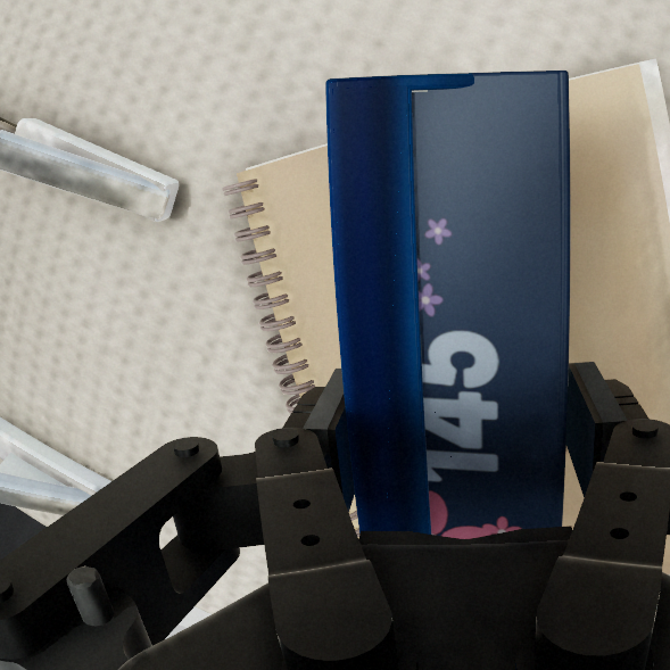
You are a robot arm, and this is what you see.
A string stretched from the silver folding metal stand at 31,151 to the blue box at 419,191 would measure 14.6 centimetres.
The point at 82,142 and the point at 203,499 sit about 16.5 centimetres from each other.
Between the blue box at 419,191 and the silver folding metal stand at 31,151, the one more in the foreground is the blue box.
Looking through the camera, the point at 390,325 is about 12.4 centimetres away.
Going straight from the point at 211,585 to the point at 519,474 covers 6.7 centimetres.
